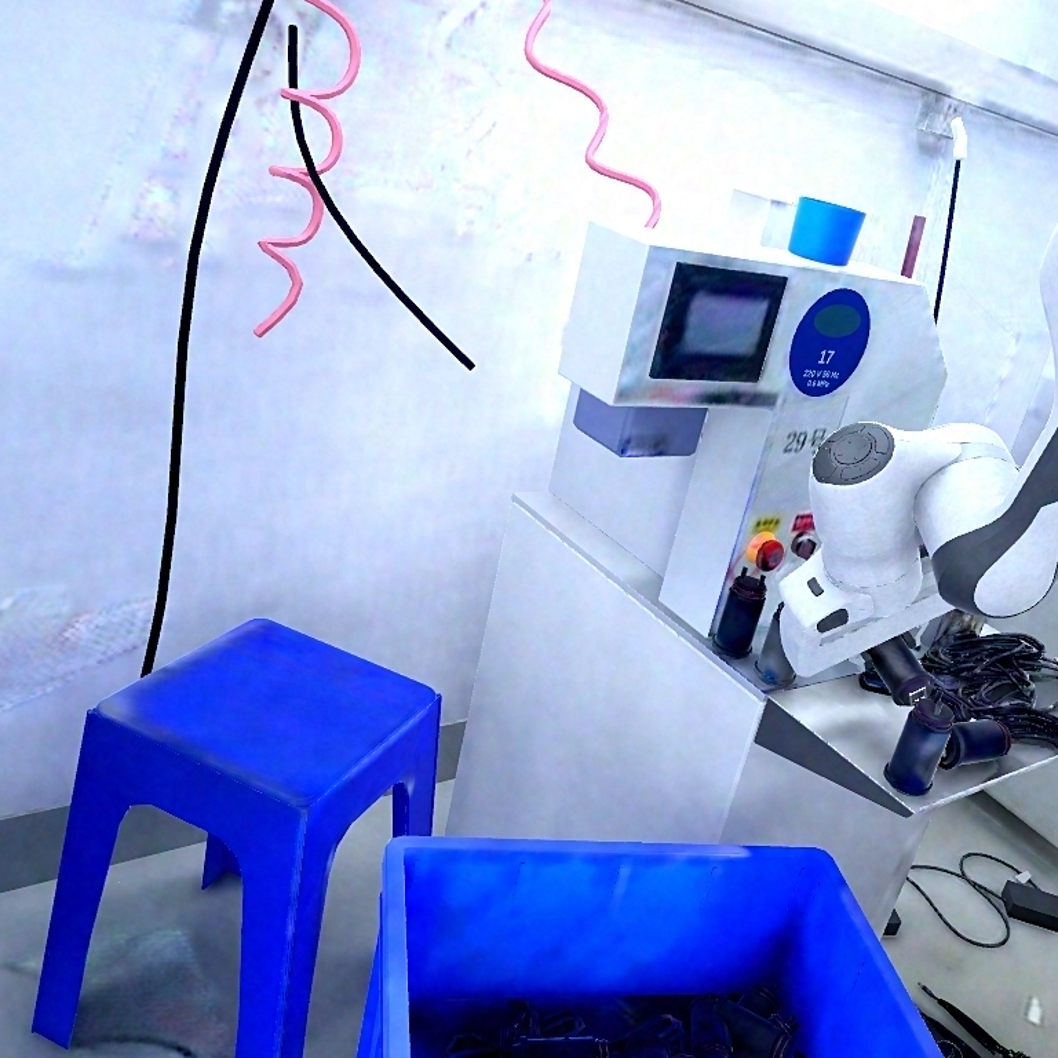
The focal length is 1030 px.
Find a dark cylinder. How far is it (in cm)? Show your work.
Pixel: (920, 739)
Endpoints: (902, 793), (939, 690)
Size in the image = √((939 - 902)² + (793 - 690)²) = 109 px
True size ≈ 10.2 cm
Distance = focal length × true size / size in the image = 1030 × 10.2 / 109 = 96.4 cm
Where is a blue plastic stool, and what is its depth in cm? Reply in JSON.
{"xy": [288, 759], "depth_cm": 113.2}
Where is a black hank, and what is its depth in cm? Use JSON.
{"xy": [1009, 715], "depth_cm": 110.9}
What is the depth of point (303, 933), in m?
1.148
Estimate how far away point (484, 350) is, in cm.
157.4
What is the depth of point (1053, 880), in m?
2.092
